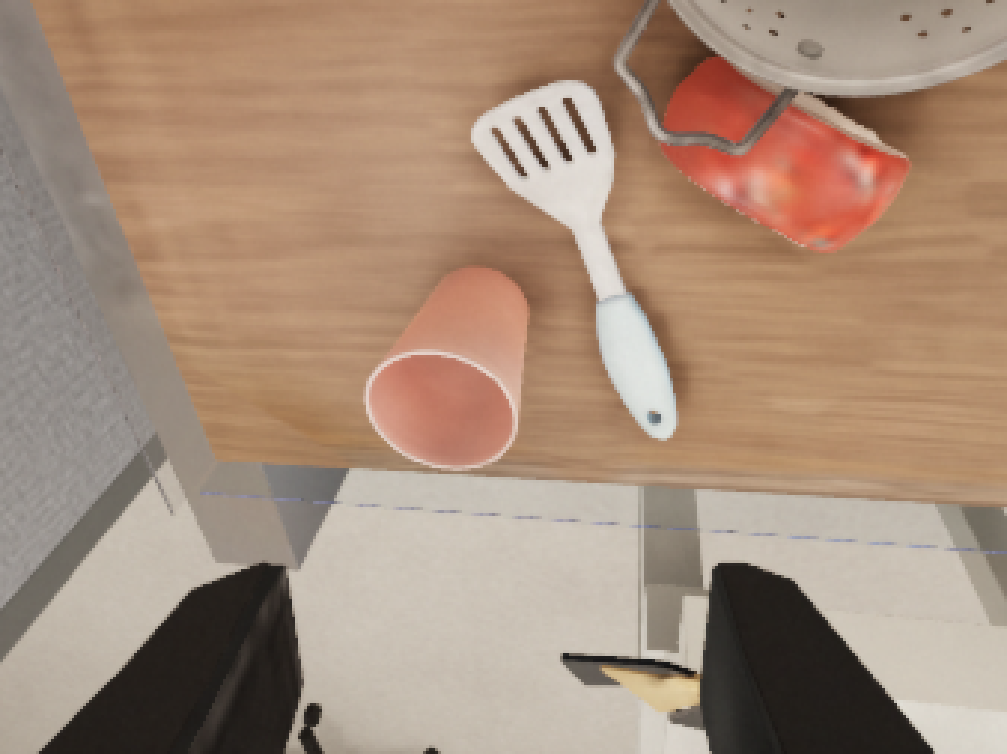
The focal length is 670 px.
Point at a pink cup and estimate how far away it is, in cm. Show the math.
Position in the image: (460, 371)
Opposite edges: (436, 467), (455, 271)
Span in pixels = sqrt((455 - 436)^2 + (467 - 271)^2) = 197 px
Physical span: about 5.9 cm
Distance from the camera = focal length * physical span / span in pixels = 670 * 5.9 / 197 = 20.1 cm
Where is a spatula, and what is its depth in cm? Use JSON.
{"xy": [627, 332], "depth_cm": 20.7}
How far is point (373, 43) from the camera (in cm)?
18.2
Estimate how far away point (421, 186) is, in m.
0.202
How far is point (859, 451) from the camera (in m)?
0.231
